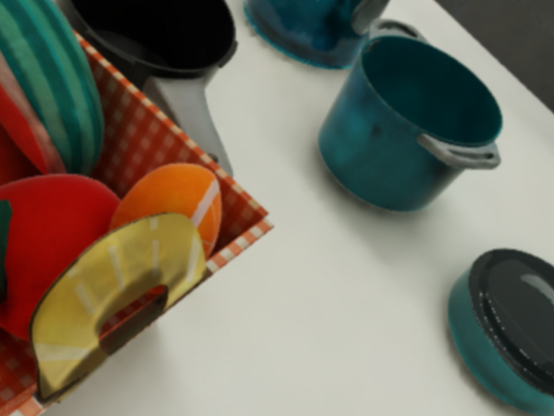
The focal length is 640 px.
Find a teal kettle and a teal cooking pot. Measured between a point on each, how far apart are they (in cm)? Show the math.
Teal kettle: pixel (339, 18), depth ≈ 54.4 cm
Teal cooking pot: pixel (404, 86), depth ≈ 51.9 cm
Gap across the image ≈ 7.9 cm
Depth gap = 54.4 - 51.9 = 2.5 cm
Distance = √(gap across the image² + depth gap²) = √(7.9² + 2.5²) = 8.3 cm
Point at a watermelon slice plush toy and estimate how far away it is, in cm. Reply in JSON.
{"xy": [3, 30], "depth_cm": 28.5}
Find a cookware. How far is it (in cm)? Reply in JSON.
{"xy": [537, 304], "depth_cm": 41.4}
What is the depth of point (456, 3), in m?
1.206
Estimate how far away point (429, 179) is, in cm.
44.6
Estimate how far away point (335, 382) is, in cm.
36.7
